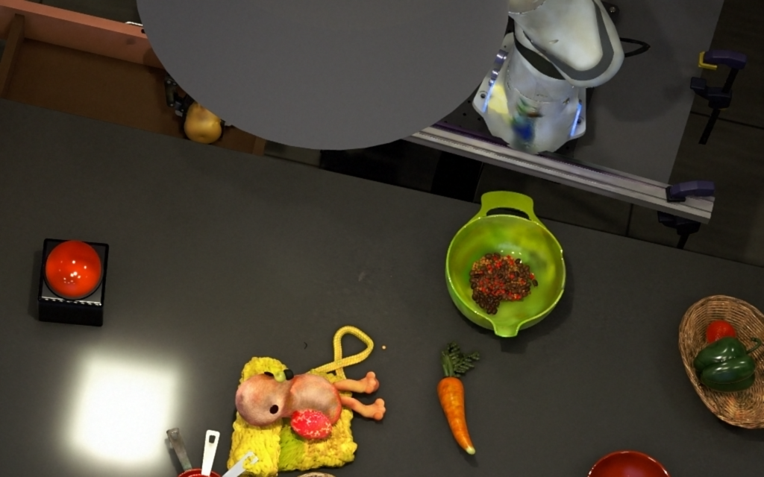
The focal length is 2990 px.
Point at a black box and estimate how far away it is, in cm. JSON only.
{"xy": [76, 285], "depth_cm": 442.5}
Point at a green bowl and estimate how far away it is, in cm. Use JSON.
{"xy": [511, 232], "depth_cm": 461.4}
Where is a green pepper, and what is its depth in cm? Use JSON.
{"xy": [727, 359], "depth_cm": 451.5}
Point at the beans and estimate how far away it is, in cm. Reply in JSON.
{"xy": [519, 275], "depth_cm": 461.8}
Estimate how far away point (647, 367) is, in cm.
458.7
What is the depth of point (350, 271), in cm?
460.3
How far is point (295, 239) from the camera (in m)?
4.617
